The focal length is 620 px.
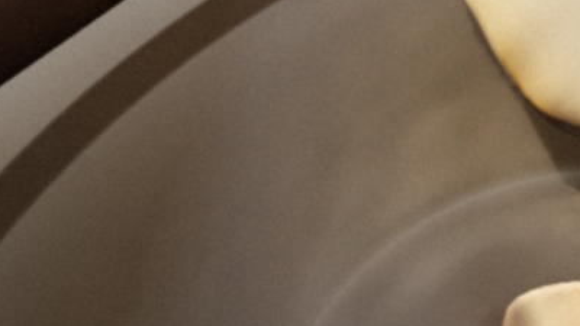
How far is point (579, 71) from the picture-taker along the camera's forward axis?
0.09 meters

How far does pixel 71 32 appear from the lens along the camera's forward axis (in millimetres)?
194

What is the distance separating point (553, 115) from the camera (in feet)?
0.28

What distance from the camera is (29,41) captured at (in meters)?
0.19

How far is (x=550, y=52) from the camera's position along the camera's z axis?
0.09m

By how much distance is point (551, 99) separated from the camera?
0.09m
